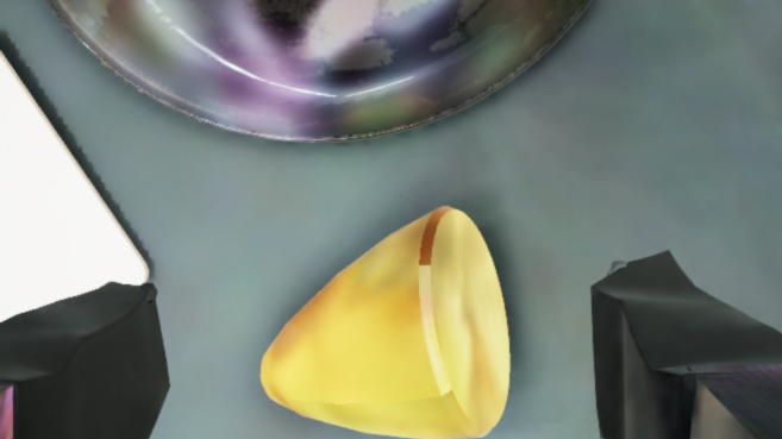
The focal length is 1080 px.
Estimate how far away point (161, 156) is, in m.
0.20
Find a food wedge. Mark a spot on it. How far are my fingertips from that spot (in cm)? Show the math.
Where the fingertips would meet: pixel (369, 309), depth: about 10.3 cm
Food wedge: pixel (437, 280), depth: about 16.6 cm
Forward = object depth - fingertip depth = 16.6 - 10.3 = 6.3 cm
Right of the fingertips: about 0.5 cm
Down from the fingertips: about -0.1 cm
Straight-line distance = sqrt(forward^2 + right^2 + down^2) = sqrt(6.3^2 + 0.5^2 + (-0.1)^2) = 6.3 cm
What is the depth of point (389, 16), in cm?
18.4
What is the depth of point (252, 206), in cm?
19.9
